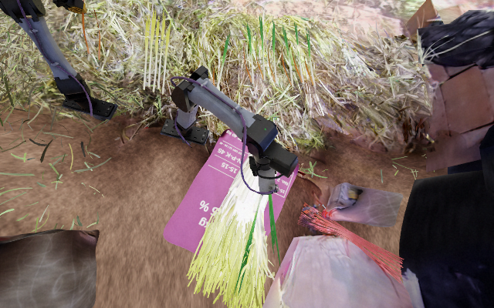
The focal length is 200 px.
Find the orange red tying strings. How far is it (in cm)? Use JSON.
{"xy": [311, 212], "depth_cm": 99.0}
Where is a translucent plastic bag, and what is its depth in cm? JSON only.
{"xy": [350, 209], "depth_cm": 92.8}
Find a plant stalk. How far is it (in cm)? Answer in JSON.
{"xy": [152, 34], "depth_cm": 108.2}
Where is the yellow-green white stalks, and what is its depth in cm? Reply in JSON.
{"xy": [231, 241], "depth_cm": 68.2}
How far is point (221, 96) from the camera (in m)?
0.489
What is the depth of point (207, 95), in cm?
48.6
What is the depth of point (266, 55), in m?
1.129
